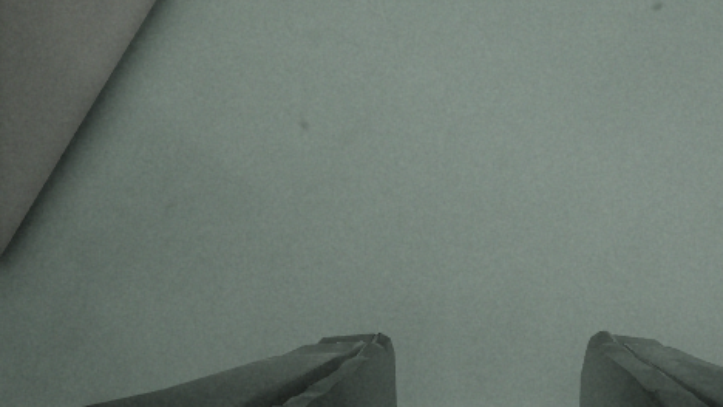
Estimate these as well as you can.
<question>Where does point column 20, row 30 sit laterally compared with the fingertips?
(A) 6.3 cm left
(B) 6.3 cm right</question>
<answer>A</answer>
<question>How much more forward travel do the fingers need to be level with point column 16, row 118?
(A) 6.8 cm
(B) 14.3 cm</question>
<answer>A</answer>
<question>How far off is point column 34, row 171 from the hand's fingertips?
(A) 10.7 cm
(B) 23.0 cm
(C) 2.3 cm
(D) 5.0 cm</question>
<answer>A</answer>
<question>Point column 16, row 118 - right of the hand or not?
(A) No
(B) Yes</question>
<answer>A</answer>
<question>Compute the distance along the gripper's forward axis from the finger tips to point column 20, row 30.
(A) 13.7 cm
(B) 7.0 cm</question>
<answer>B</answer>
